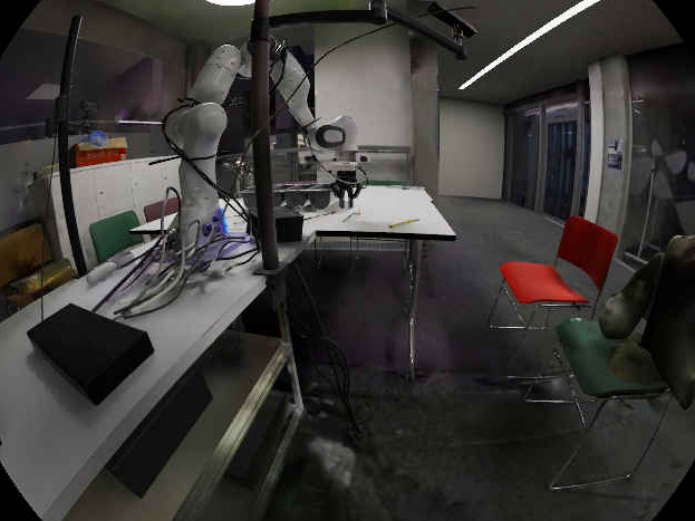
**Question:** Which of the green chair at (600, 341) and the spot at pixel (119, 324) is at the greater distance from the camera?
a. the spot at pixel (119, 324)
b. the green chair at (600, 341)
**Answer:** b.

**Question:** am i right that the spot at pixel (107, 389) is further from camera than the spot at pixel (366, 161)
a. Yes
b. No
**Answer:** b.

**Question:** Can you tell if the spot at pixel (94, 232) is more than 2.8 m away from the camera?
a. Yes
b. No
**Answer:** b.

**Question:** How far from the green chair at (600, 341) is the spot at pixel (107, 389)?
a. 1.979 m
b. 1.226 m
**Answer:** b.

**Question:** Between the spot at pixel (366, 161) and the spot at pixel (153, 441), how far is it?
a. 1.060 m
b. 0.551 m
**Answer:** a.

